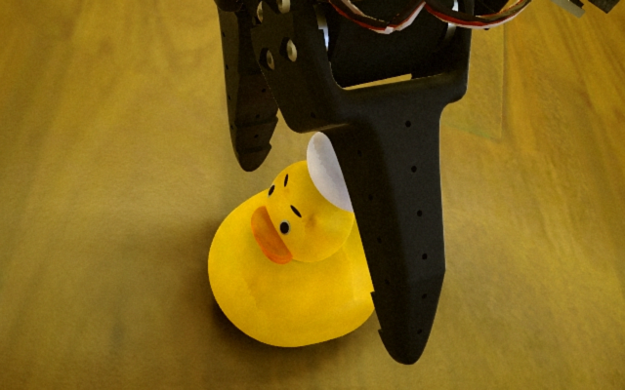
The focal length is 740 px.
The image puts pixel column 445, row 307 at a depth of 24.8 centimeters.
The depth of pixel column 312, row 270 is 21.0 centimeters.
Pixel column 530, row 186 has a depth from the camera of 29.8 centimeters.
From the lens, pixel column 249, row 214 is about 21.6 centimeters away.
